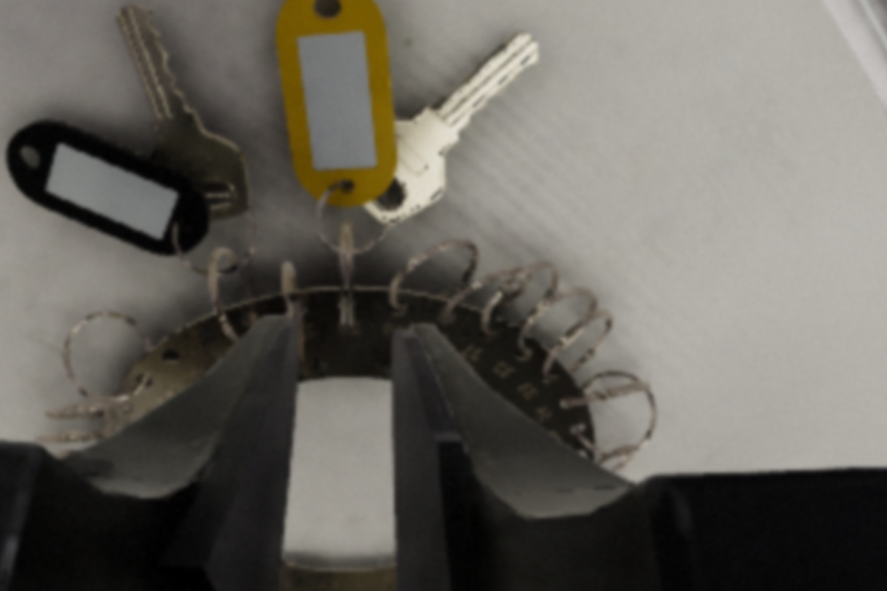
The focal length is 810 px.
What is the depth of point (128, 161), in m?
0.166
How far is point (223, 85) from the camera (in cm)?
16.3
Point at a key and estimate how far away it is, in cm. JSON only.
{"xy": [212, 156], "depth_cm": 16.7}
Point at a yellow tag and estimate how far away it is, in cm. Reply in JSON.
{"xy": [333, 111], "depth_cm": 16.1}
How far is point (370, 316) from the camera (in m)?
0.184
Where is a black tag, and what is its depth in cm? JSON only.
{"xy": [63, 181], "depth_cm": 17.1}
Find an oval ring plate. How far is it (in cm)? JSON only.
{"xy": [522, 384], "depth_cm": 19.8}
